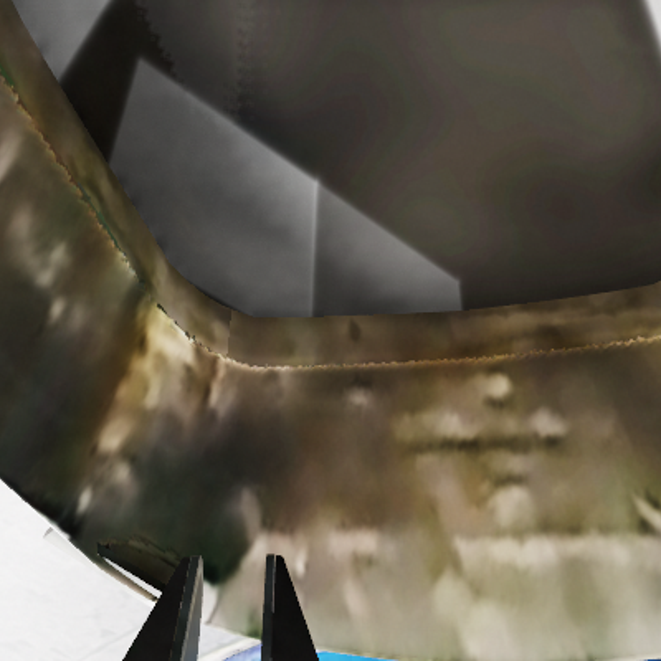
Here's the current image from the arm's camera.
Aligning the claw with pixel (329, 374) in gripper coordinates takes 1.8cm to the right and 3.5cm down.
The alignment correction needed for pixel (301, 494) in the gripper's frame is 1.1cm to the right and 5.3cm down.
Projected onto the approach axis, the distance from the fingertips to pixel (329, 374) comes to 11.2cm.
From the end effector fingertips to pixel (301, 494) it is 9.8cm.
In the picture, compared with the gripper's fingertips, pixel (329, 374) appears higher.
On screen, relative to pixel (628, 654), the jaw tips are higher.
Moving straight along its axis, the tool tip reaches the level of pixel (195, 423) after 9.4cm.
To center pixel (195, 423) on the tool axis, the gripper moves 1.7cm to the left and 3.9cm down.
